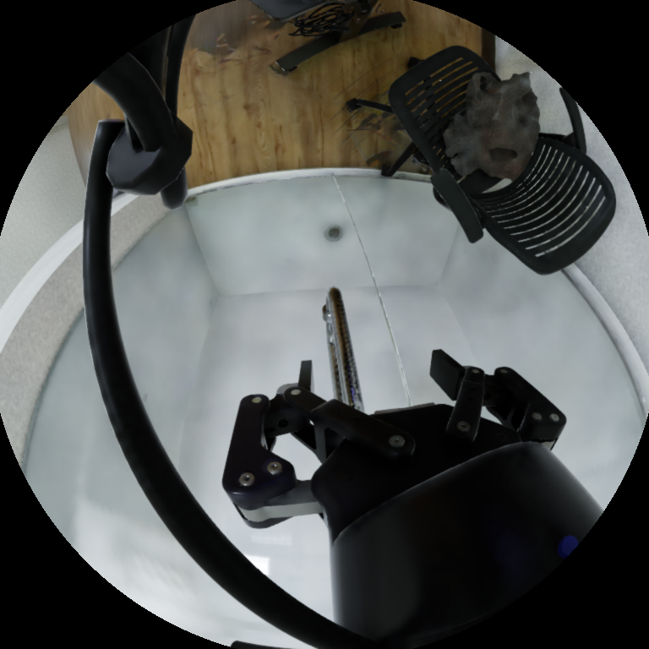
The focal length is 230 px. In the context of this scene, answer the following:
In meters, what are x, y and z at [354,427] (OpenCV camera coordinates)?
(0.011, 0.037, 0.076)

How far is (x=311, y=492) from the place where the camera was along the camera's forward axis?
6.2cm

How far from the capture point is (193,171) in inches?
33.66

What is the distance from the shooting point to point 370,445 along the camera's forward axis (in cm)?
6.9

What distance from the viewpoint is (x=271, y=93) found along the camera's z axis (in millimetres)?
625

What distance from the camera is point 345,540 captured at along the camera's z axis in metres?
0.036

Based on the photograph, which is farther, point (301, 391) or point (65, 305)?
point (65, 305)

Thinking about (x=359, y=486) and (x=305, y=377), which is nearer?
(x=359, y=486)

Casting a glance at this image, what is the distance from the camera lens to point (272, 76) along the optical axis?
55.9 cm

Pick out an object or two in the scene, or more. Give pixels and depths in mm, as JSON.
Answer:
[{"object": "grey towel", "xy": [470, 116], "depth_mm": 390}, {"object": "grey-brown towel", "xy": [499, 133], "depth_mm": 346}, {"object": "black chair", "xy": [459, 201], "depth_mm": 421}]

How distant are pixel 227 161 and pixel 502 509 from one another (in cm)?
126.7

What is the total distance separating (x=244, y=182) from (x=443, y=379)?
118.9cm

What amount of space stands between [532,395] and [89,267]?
0.152 meters

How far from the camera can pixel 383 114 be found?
0.722m

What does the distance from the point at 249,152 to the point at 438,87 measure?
2.775 ft

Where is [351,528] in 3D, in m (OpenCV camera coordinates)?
(0.006, 0.046, 0.038)

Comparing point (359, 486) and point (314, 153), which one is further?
point (314, 153)

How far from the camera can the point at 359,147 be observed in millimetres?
857
